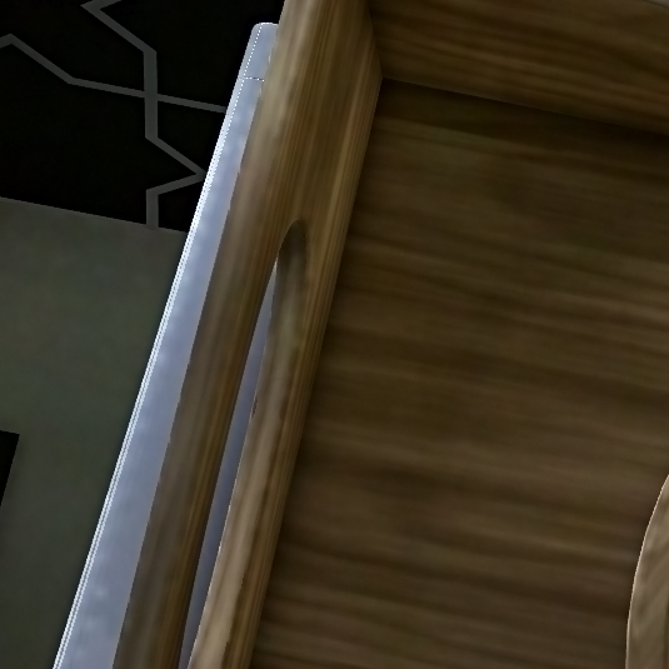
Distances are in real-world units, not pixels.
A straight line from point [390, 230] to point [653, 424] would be 9.2 cm long.
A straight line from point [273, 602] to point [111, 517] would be 5.1 cm long.
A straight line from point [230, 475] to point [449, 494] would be 6.0 cm long.
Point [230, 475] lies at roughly 66.7 cm from the camera.
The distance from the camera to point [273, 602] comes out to 64.4 cm.
